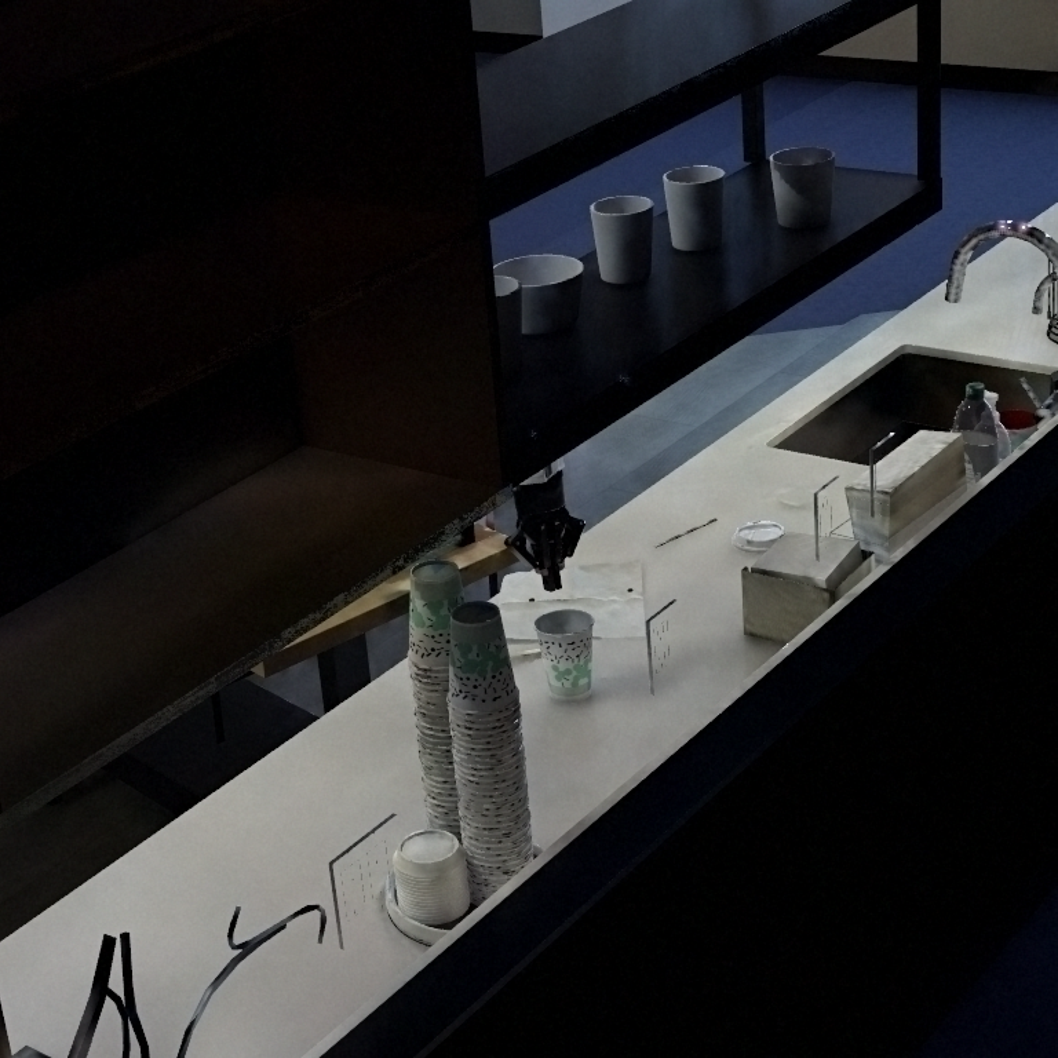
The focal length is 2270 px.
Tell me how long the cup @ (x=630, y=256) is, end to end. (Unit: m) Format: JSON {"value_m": 0.12}
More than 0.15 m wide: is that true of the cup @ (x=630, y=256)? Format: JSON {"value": false}
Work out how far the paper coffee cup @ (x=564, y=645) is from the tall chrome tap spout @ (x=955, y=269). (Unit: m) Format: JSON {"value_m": 1.23}
